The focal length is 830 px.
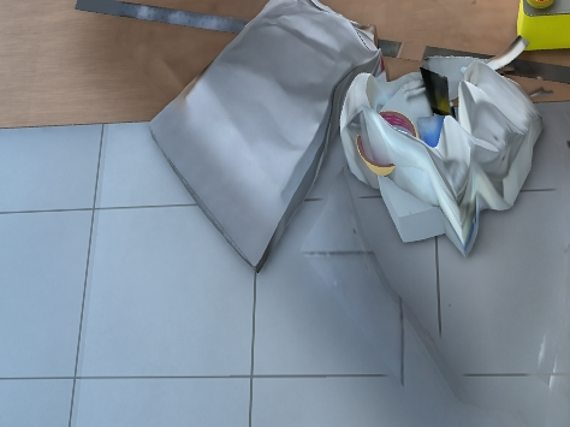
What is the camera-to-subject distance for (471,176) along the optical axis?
1138mm

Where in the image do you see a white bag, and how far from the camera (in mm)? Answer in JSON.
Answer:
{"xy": [486, 142], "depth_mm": 1142}

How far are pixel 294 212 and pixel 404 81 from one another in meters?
0.260

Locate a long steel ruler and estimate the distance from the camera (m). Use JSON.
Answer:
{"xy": [147, 13], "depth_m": 1.451}

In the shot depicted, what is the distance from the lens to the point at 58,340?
4.171 feet

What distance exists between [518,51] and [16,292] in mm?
866

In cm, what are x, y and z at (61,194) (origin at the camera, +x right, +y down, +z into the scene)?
(-36.4, -3.1, 136.0)

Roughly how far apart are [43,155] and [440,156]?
67.2 centimetres

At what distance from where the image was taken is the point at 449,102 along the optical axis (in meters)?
1.212

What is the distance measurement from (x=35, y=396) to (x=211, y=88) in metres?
0.547

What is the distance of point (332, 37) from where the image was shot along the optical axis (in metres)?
1.286

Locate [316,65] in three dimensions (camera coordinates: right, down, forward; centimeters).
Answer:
(5.0, -23.0, 129.2)

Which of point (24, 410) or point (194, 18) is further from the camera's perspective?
point (194, 18)

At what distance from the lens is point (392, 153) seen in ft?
3.794

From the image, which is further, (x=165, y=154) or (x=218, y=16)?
(x=218, y=16)

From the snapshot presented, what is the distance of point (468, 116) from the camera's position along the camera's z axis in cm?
117.0

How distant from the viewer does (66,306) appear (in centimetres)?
128.9

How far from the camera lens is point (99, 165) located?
136.7 cm
